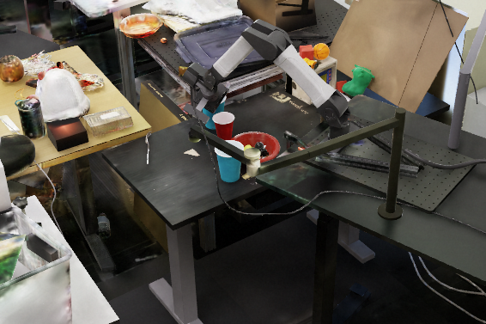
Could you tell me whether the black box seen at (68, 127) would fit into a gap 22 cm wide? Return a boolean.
true
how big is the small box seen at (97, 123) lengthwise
About 16 cm.
